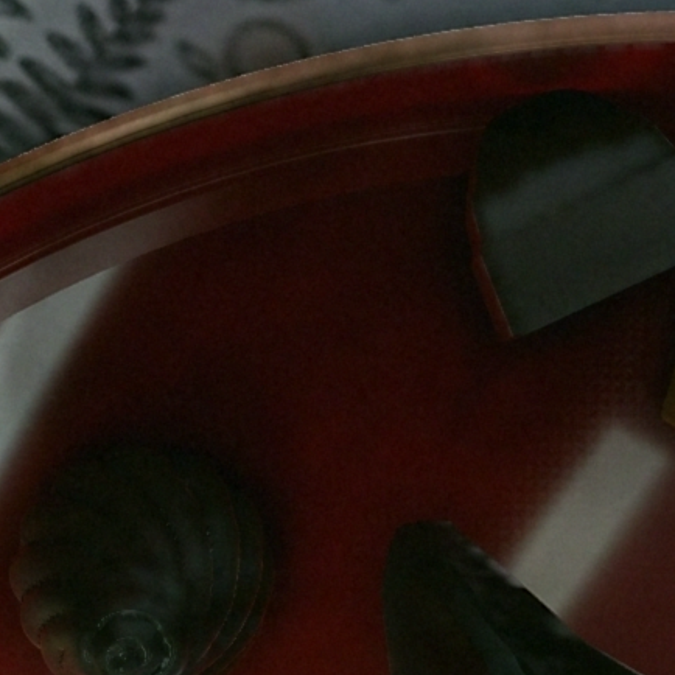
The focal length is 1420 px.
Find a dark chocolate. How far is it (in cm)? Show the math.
Position in the image: (122, 568)
Edges: (20, 617), (262, 536)
Apparent size = √((262 - 20)² + (617 - 536)²) = 255 px
Physical size ≈ 2.8 cm
Distance from the camera = focal length · physical size / apparent size = 1420 · 2.8 / 255 = 15.6 cm
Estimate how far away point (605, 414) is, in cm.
15.9
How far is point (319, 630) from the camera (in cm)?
16.6
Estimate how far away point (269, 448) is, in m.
0.160
